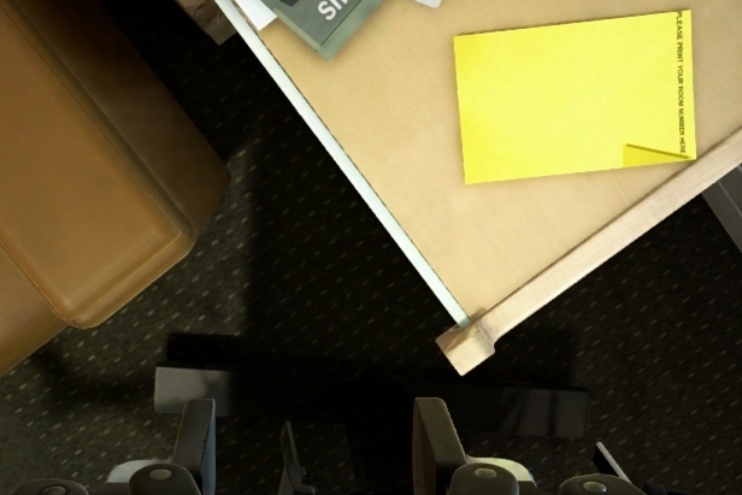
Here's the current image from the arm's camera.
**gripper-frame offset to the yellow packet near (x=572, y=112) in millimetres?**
Right by 177 mm / up by 48 mm / forward by 374 mm.

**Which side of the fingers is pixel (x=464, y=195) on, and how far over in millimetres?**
Right by 111 mm.

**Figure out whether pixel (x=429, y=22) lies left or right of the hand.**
Right.

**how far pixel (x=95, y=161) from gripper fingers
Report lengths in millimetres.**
391 mm.

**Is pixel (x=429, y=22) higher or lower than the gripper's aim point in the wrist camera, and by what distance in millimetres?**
Up by 103 mm.

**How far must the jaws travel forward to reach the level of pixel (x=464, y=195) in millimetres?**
372 mm.

